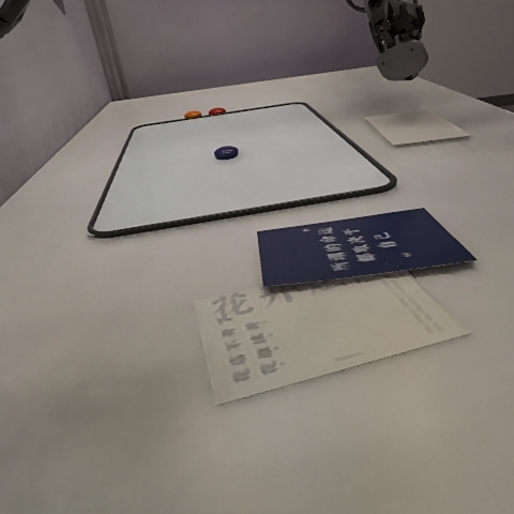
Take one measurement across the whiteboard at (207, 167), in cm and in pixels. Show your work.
Actual span ≈ 29.8 cm
Endpoints: (106, 184), (355, 143)
Apparent span = sqrt((355 - 106)^2 + (184 - 143)^2) = 252 px
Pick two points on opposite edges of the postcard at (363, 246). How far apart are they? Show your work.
Actual span ≈ 14.2 cm
Endpoints: (260, 261), (450, 234)
Apparent span = sqrt((450 - 260)^2 + (261 - 234)^2) = 192 px
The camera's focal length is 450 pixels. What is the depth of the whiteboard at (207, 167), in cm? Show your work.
Depth = focal length * actual span / apparent span = 450 * 29.8 / 252 = 53.2 cm
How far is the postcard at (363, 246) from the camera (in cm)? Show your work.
Depth = focal length * actual span / apparent span = 450 * 14.2 / 192 = 33.3 cm
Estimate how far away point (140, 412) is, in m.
0.221
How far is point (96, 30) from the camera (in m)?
0.973
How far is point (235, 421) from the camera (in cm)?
21.0
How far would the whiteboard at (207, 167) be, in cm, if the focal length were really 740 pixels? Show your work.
Depth = focal length * actual span / apparent span = 740 * 29.8 / 252 = 87.5 cm
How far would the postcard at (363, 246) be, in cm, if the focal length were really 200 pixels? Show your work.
Depth = focal length * actual span / apparent span = 200 * 14.2 / 192 = 14.8 cm
